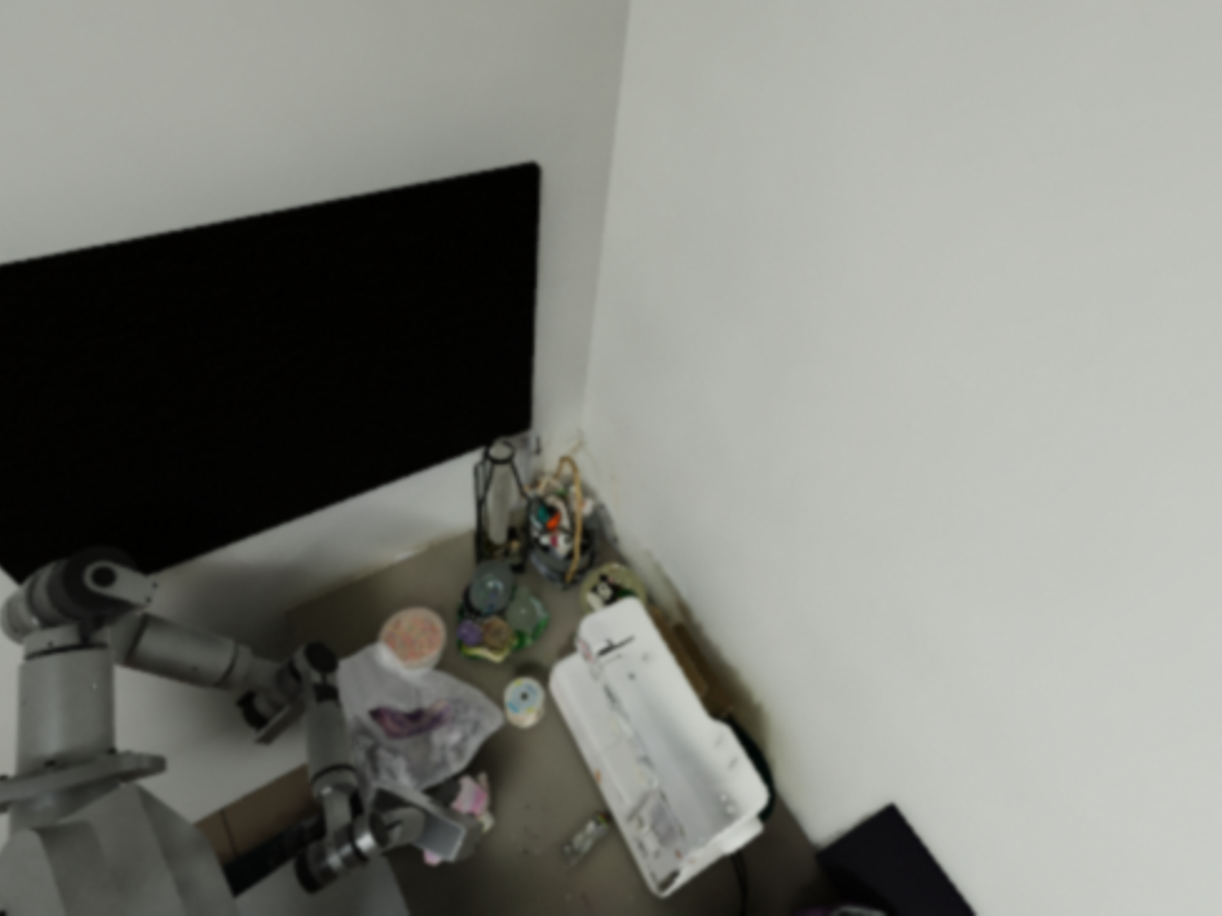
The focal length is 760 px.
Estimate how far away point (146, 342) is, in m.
0.84
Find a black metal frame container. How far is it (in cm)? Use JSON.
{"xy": [488, 543], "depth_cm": 146.0}
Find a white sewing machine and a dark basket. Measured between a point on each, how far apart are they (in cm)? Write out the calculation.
White sewing machine: pixel (676, 786), depth ≈ 104.1 cm
Dark basket: pixel (555, 563), depth ≈ 146.6 cm
Gap across the image ≈ 33.1 cm
Depth gap = 146.6 - 104.1 = 42.5 cm
Distance = √(gap across the image² + depth gap²) = √(33.1² + 42.5²) = 53.9 cm
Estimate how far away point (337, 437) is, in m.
1.11
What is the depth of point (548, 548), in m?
1.51
